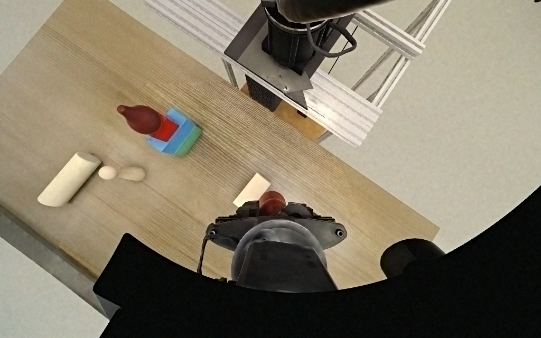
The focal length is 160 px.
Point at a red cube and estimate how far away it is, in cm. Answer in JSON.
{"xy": [163, 131], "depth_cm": 20.3}
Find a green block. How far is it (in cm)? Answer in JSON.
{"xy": [181, 152], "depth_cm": 26.3}
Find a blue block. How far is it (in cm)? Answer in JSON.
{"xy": [168, 147], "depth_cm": 22.7}
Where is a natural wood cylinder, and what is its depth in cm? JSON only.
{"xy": [73, 168], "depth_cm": 24.6}
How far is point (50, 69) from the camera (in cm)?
28.5
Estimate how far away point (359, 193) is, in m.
0.28
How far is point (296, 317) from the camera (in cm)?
1.5
